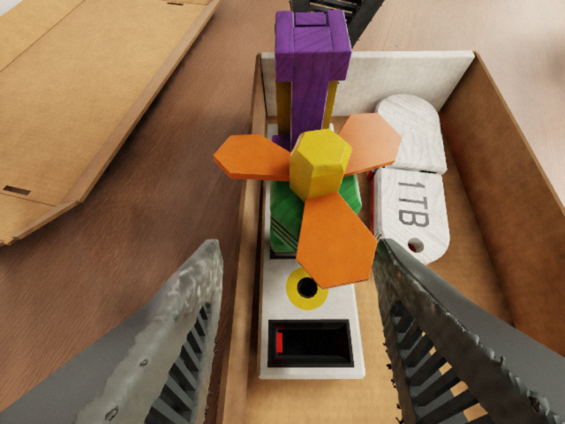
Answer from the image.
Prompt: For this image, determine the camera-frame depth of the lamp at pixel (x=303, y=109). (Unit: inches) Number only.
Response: 4.7

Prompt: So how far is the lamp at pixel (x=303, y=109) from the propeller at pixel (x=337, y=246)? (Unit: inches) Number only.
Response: 2.9

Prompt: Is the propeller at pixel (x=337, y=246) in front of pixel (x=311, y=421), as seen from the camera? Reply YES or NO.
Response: YES

